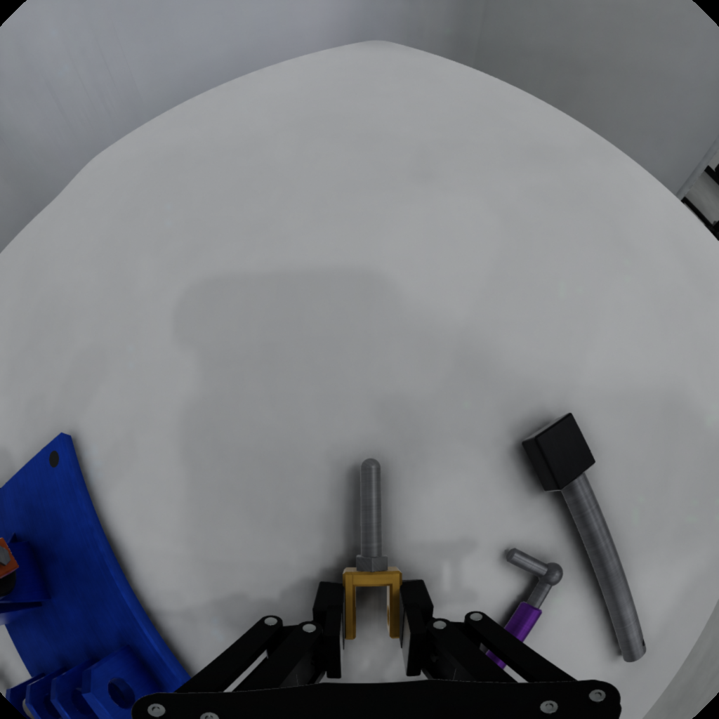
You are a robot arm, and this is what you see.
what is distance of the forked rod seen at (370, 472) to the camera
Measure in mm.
108 mm
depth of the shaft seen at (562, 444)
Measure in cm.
10.9 cm
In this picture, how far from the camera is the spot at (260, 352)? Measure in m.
0.137 m
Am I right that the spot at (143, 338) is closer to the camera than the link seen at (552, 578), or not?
no
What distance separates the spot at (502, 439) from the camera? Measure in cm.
12.3 cm
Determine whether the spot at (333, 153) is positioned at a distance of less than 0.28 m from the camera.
yes
